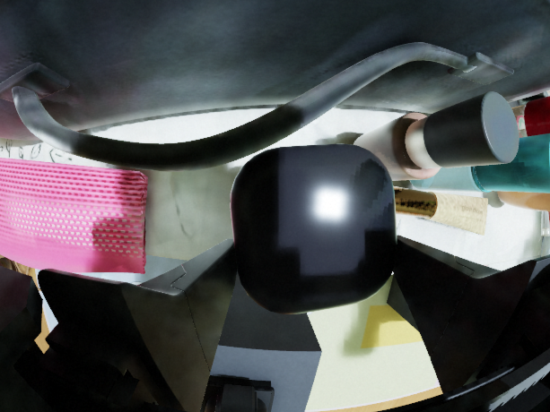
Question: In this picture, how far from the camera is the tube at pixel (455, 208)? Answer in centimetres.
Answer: Depth: 16.5 cm.

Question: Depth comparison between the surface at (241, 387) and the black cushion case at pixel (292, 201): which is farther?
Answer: The farther one is the surface at (241, 387).

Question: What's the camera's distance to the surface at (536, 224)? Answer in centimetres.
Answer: The surface at (536, 224) sits about 20.2 cm away.

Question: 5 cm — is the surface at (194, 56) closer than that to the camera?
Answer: Nope

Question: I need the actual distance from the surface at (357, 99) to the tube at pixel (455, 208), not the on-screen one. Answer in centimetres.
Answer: Roughly 11.7 cm in a straight line.

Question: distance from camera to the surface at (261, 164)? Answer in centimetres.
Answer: Around 9.0 cm.

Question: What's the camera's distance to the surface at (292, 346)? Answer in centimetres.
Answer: That's 19.6 cm.

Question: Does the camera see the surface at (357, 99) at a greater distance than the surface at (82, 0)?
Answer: Yep

